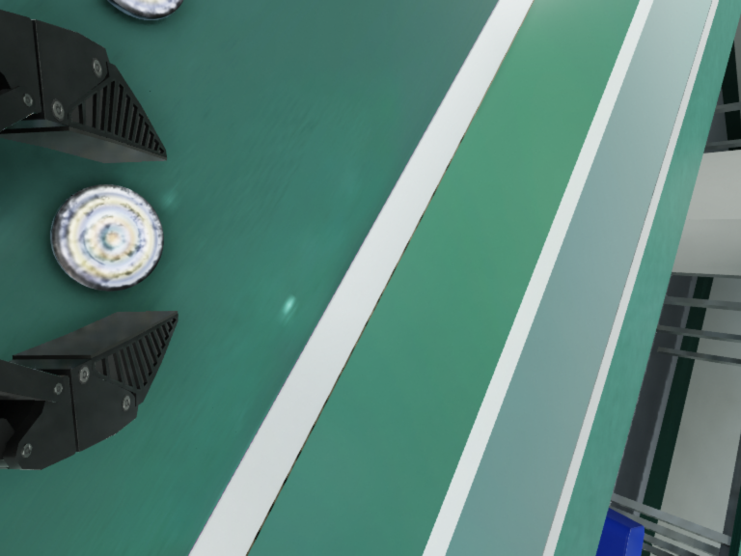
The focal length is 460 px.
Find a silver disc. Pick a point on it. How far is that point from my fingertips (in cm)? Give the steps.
Where the fingertips would meet: at (147, 237), depth: about 20.1 cm
Silver disc: at (121, 231), depth: about 20.6 cm
Ahead = object depth - fingertip depth = 20.6 - 20.1 = 0.5 cm
Right of the fingertips: about -1.4 cm
Down from the fingertips: about -0.3 cm
Distance = sqrt(ahead^2 + right^2 + down^2) = sqrt(0.5^2 + (-1.4)^2 + (-0.3)^2) = 1.5 cm
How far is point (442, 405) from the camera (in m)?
0.396
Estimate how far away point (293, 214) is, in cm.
27.9
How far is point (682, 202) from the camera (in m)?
0.919
